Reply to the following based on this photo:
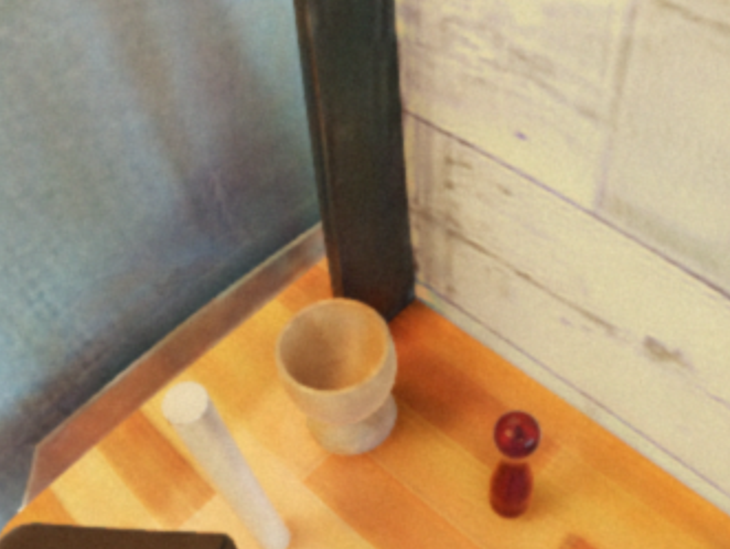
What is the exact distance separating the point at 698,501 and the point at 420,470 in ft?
0.402

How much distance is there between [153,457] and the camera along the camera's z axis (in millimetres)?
339

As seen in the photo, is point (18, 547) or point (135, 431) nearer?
point (18, 547)

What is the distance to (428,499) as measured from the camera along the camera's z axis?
31.0 centimetres

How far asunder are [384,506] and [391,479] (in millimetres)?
13

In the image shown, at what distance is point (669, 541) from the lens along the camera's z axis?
0.926ft

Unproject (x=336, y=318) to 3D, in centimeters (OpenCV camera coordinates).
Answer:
(-1.2, 1.9, 31.9)

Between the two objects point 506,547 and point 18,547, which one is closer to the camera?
point 18,547

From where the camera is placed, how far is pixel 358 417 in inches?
11.72

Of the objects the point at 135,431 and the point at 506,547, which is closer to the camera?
the point at 506,547

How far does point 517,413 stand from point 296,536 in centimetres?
11.6

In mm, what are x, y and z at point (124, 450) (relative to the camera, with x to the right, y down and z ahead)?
(-116, 82, 343)

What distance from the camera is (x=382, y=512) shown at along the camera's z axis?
0.309 meters

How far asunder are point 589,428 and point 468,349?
0.070 meters

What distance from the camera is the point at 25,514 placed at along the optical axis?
326mm

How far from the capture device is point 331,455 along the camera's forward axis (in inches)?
12.98

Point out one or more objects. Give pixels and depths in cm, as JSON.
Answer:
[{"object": "dark red wooden pin", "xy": [525, 431], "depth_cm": 24.8}, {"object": "pale wooden egg cup", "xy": [327, 373], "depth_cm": 32.6}, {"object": "pale wooden stick", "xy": [232, 468], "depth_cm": 24.2}]

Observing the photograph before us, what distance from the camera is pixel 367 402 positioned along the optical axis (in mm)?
291
